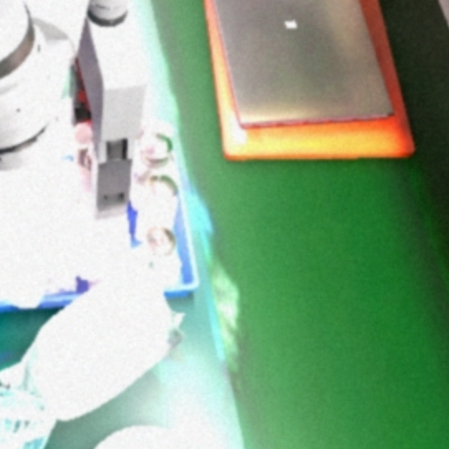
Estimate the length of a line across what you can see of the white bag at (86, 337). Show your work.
True span ≈ 11.7 cm
Edges: (64, 308), (126, 387)
Apparent span = √((126 − 64)² + (387 − 308)²) = 100 px
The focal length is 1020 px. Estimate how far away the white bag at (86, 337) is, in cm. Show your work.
Depth = focal length × true span ÷ apparent span = 1020 × 11.7 ÷ 100 = 119.3 cm
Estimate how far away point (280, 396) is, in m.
1.239
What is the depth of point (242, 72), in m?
1.462
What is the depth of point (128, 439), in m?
1.177
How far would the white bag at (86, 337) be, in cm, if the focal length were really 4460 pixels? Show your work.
Depth = focal length × true span ÷ apparent span = 4460 × 11.7 ÷ 100 = 521.8 cm
